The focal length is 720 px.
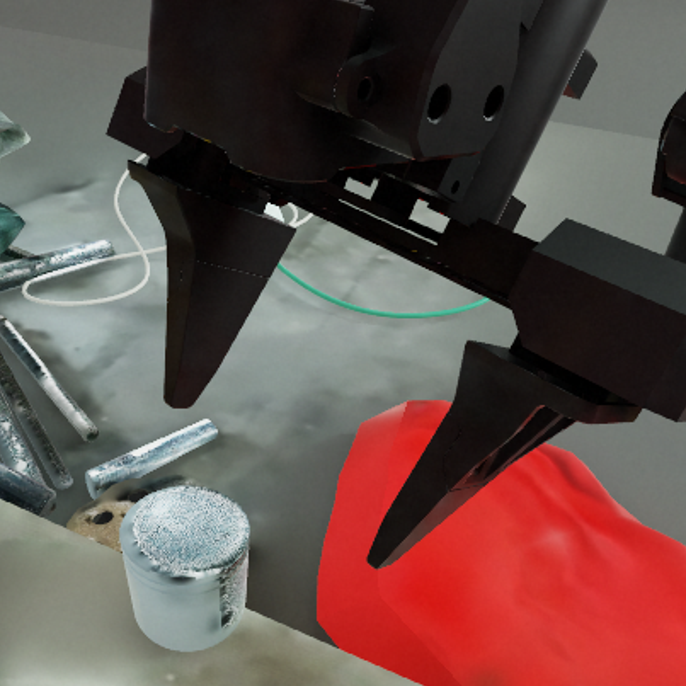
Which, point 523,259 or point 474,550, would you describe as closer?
point 523,259

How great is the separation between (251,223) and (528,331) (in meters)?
0.118

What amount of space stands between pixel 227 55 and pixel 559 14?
0.278 feet

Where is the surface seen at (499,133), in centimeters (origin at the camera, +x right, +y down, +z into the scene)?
(3.7, -5.0, 17.7)

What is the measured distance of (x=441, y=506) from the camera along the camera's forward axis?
18.4 cm

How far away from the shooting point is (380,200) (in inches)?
7.84

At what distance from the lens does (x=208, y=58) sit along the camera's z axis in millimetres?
134

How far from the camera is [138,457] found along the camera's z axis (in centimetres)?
59.2

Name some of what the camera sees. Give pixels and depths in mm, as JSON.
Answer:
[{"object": "silver piston", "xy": [184, 588], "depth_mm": 325}]

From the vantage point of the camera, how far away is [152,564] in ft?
1.064

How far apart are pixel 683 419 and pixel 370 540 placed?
37.8 centimetres

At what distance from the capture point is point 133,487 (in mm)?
573

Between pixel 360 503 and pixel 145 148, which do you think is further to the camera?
pixel 360 503

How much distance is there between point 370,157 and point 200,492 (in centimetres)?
26.3

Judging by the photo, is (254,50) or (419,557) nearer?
(254,50)

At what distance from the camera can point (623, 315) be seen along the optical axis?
0.458 feet

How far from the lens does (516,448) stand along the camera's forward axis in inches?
7.52

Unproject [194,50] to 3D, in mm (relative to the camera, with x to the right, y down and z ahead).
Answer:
(-28, -54, 136)
